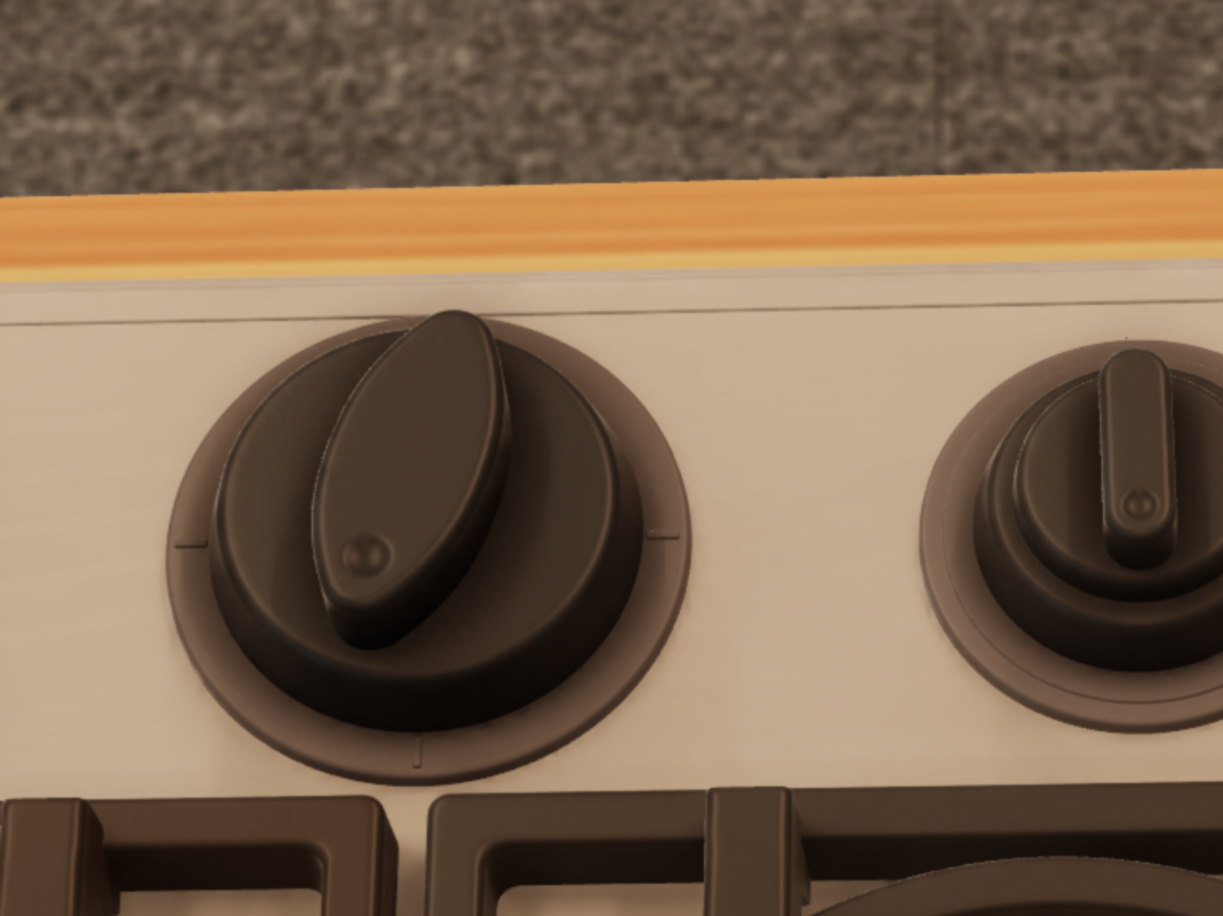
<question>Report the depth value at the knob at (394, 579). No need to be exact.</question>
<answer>approx. 0.66 metres</answer>
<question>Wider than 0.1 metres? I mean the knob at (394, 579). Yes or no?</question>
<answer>no</answer>
